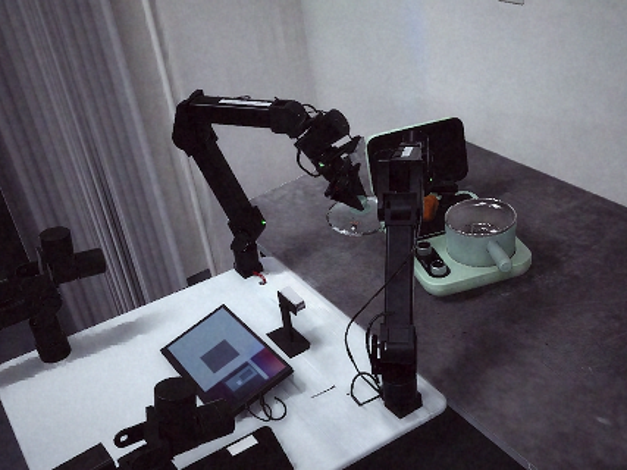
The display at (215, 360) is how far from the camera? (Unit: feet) 5.2
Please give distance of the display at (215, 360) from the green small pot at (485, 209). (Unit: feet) 2.4
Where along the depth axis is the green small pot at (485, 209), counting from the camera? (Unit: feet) 5.9
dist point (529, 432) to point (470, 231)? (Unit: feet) 1.8
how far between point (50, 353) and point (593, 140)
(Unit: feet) 4.6
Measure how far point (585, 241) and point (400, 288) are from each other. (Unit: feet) 2.1
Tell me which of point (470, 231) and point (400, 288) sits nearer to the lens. point (400, 288)
